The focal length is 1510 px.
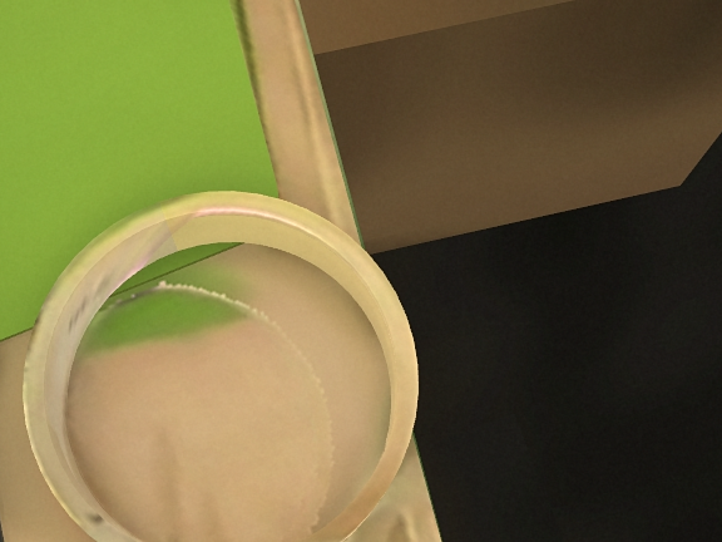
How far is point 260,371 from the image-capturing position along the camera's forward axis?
0.327 meters

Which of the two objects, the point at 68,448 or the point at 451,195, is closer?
the point at 68,448

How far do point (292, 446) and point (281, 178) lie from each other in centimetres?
6.0

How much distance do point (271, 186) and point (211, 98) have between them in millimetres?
25

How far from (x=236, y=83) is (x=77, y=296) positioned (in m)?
0.066

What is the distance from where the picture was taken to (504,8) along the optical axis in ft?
2.011

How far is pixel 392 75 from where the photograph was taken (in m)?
0.651

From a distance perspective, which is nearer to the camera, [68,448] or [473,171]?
[68,448]

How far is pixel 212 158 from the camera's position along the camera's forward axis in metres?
0.335

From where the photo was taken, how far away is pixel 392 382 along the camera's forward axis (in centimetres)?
31.6

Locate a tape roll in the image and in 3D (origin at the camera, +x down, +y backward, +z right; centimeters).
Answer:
[206,212], at (-1.2, -30.4, -3.1)

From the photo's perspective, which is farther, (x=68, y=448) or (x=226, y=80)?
(x=226, y=80)

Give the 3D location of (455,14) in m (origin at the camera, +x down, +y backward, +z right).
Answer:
(-0.104, -0.612, 0.038)

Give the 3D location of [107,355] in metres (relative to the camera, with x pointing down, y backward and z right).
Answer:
(0.018, -0.327, -0.055)

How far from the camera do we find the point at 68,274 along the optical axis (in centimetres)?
30.0

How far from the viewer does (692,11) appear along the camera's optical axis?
2.165ft

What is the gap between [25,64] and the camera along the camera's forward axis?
340mm

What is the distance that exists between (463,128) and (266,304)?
428mm
